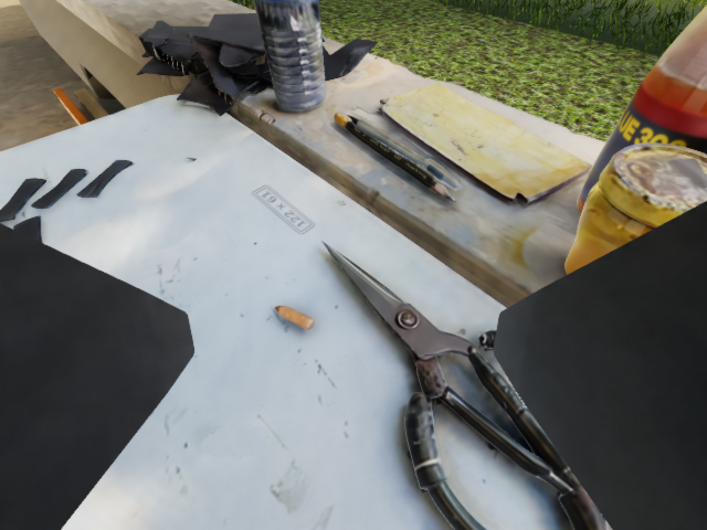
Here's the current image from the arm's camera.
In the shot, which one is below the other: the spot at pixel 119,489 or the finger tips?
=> the spot at pixel 119,489
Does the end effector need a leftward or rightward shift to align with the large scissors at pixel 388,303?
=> right
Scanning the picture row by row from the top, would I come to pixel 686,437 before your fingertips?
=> no
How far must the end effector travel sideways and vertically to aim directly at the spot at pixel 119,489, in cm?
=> 11.6 centimeters to the left, then 12.6 centimeters down
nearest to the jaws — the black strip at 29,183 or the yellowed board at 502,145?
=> the yellowed board
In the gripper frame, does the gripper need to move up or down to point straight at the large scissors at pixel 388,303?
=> down
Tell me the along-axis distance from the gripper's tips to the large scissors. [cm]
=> 13.0 centimeters
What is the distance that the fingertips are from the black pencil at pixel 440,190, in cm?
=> 23.0 centimeters
